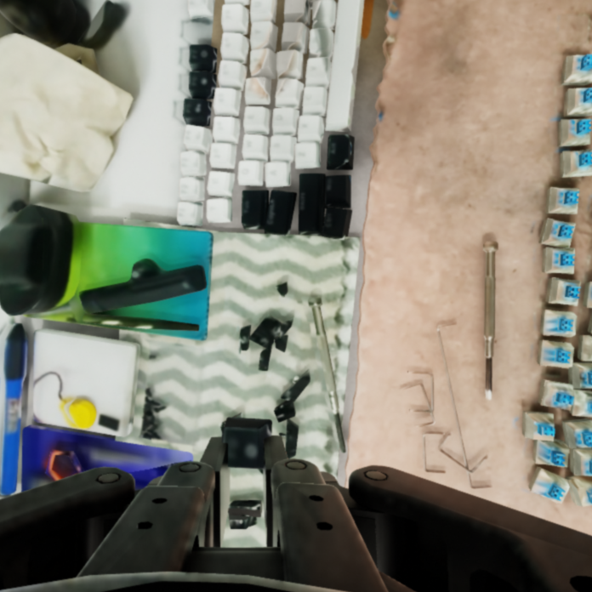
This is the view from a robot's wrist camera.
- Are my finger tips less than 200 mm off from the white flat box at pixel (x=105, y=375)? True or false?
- true
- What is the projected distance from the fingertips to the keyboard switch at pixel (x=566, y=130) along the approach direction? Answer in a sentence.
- Along the tool axis, the keyboard switch at pixel (x=566, y=130) sits beyond the tool tip by 60 mm.
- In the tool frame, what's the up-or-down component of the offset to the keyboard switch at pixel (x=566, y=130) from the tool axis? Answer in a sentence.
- Aligning the fingers with the keyboard switch at pixel (x=566, y=130), as seen in the wrist camera, takes a vertical move of 159 mm up.
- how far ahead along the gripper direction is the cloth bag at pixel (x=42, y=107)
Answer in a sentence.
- The approach-axis offset between the TCP and the cloth bag at pixel (x=42, y=107) is 79 mm.
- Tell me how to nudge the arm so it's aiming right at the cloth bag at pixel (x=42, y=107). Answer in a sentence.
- The gripper is lined up with the cloth bag at pixel (x=42, y=107) once it moves 128 mm left and 184 mm up.
